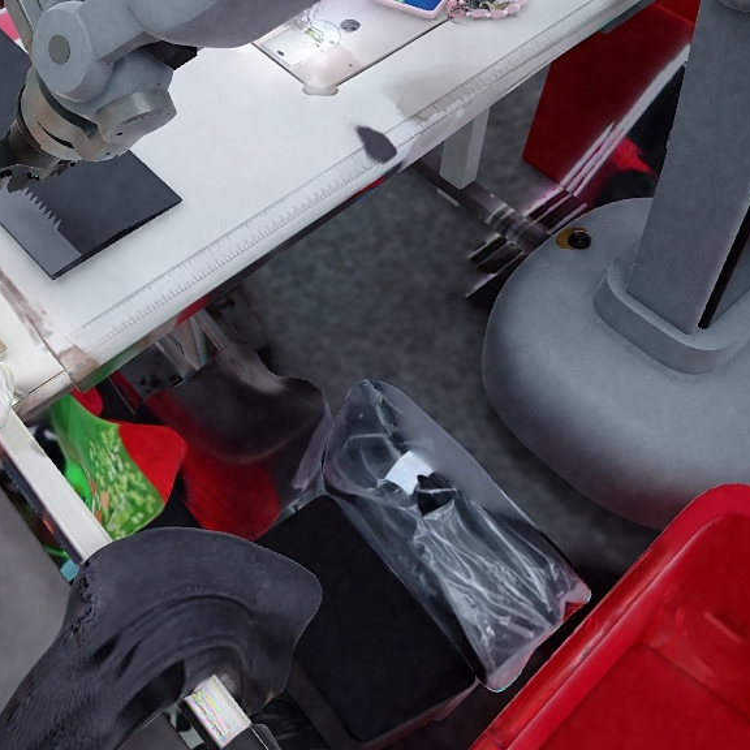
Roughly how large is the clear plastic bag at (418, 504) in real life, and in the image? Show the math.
Real size ≈ 35.5 cm
Endpoints: (338, 414), (542, 643)
Apparent size = √((542 - 338)² + (643 - 414)²) = 307 px
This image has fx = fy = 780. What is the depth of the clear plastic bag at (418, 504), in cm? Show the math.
Distance from the camera = focal length · real size / apparent size = 780 · 35.5 / 307 = 90.2 cm
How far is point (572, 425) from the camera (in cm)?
125.0
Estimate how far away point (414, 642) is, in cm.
91.1
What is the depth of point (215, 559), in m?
0.660
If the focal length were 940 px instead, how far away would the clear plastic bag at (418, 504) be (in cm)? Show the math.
Distance from the camera = focal length · real size / apparent size = 940 · 35.5 / 307 = 108.7 cm
